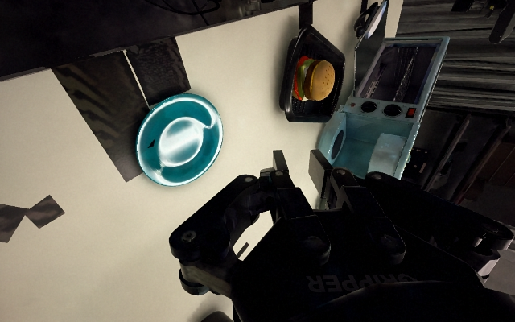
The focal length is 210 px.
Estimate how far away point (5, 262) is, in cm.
15.7
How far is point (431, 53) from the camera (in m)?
0.625
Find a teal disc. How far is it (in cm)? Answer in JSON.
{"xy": [170, 156], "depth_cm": 23.6}
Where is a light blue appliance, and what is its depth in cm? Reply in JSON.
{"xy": [380, 119], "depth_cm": 53.1}
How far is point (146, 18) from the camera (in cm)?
84.6
